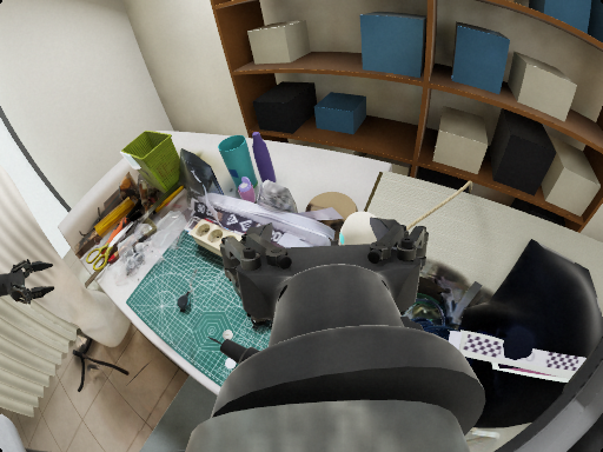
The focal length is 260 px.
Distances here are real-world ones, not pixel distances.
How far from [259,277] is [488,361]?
15.47 inches

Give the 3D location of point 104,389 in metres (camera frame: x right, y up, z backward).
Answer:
(-1.191, -0.984, -1.010)

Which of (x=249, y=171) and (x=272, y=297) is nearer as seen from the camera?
(x=272, y=297)

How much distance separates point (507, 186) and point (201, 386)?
5.254 ft

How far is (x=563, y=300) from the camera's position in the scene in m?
0.286

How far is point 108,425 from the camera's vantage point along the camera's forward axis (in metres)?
0.863

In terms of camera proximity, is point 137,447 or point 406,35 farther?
point 137,447

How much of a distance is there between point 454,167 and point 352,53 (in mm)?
806

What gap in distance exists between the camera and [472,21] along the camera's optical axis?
29.01 inches

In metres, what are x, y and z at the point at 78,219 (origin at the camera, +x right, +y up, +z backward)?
(-0.960, 0.028, -0.819)

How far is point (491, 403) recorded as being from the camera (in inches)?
10.10

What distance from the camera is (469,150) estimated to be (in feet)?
3.151

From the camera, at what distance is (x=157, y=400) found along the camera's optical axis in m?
0.990

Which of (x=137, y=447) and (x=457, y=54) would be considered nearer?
(x=457, y=54)

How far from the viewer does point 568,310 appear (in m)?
0.270

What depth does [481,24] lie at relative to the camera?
2.368ft

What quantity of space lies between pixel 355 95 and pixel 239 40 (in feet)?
2.434
